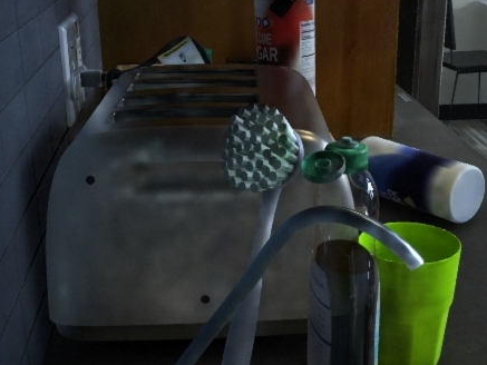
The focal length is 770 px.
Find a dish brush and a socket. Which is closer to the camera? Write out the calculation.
Dish brush: at (269, 155), depth ≈ 52.3 cm
Socket: at (72, 62), depth ≈ 87.3 cm
Depths: 52.3 < 87.3
Closer: dish brush
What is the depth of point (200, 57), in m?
0.99
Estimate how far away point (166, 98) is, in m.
0.74
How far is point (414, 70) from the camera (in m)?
2.01
